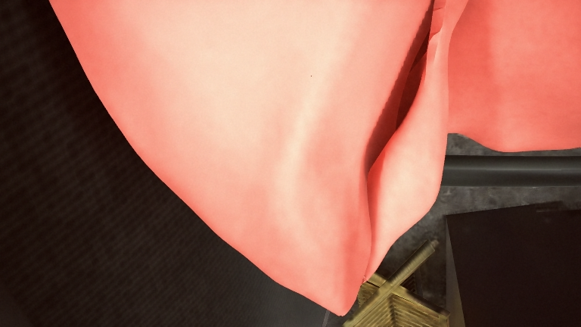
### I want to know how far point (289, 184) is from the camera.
about 102 millimetres

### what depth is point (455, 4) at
about 137 millimetres

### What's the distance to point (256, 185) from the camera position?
about 106 millimetres

